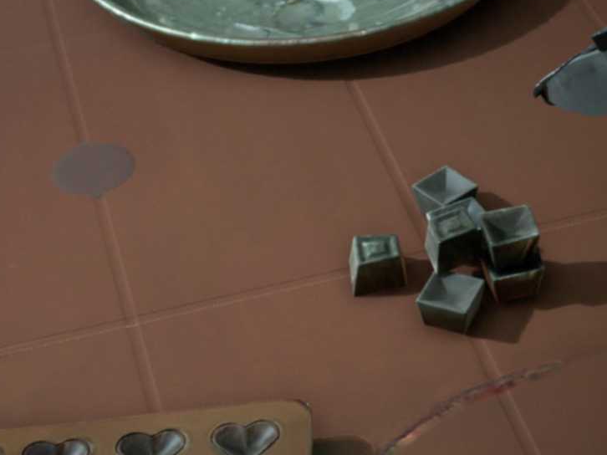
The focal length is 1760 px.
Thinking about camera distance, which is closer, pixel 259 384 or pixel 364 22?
pixel 259 384

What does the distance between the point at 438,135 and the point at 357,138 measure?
4.3cm

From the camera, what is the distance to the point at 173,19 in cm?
102.6

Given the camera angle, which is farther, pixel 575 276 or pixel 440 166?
pixel 440 166

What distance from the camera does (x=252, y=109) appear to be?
954mm

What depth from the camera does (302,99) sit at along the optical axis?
957 millimetres

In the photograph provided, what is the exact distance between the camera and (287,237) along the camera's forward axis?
0.868 meters

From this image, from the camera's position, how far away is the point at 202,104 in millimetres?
961

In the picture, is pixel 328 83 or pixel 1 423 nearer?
pixel 1 423

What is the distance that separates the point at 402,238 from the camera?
0.860 metres

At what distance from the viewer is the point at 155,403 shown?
78.7cm

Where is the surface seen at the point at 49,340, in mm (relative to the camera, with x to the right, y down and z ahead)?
(-119, 53, 824)

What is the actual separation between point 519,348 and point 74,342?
20.6 centimetres

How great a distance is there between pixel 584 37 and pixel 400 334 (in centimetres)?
25.9

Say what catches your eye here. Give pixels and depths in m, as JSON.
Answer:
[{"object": "molded sweet", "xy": [439, 196], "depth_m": 0.865}, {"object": "square sweet", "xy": [501, 240], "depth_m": 0.810}]

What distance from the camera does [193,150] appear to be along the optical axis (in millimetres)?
928

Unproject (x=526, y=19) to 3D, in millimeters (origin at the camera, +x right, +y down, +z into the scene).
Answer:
(126, -118, 1000)

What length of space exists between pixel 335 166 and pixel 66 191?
140mm
